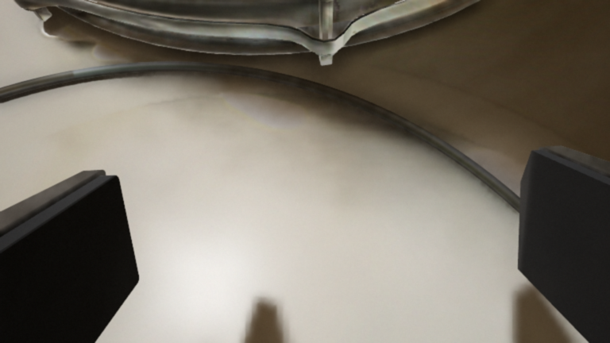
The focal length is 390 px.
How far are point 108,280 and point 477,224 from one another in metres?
0.124

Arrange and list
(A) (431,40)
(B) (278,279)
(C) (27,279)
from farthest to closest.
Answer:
(A) (431,40) → (B) (278,279) → (C) (27,279)

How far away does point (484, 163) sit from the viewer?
6.08 inches

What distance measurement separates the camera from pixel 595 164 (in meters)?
0.060

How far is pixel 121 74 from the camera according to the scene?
181 millimetres

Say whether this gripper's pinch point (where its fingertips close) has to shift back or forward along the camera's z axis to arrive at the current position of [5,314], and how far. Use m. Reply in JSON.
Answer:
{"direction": "back", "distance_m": 0.031}

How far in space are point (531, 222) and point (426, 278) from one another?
0.071 meters

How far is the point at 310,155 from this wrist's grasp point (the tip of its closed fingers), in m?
0.085

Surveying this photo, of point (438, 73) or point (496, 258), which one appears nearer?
point (496, 258)

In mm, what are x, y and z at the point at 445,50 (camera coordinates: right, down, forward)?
(64, -55, 179)

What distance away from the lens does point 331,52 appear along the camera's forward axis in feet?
0.521

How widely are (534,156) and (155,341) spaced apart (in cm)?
12.5

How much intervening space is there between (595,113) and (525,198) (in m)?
0.122

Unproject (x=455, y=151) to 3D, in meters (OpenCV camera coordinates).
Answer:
(0.058, -0.008, 0.151)

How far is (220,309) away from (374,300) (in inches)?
2.07

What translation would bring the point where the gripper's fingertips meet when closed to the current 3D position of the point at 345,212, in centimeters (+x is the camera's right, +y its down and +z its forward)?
(1.2, 0.6, 7.2)

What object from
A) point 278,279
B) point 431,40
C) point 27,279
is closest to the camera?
point 27,279

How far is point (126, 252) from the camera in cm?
7.5

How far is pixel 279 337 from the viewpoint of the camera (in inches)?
5.14

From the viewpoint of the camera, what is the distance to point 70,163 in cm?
16.2

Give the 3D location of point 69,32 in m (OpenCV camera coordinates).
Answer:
(-0.115, -0.068, 0.193)

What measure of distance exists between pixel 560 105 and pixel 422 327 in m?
0.109

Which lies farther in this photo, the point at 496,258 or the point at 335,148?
the point at 335,148

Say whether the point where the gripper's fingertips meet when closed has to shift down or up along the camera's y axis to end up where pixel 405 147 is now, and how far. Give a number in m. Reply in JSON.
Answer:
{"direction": "up", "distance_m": 0.019}

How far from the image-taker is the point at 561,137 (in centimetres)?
15.8

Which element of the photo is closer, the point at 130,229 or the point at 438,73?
the point at 130,229

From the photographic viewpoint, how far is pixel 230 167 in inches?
6.22
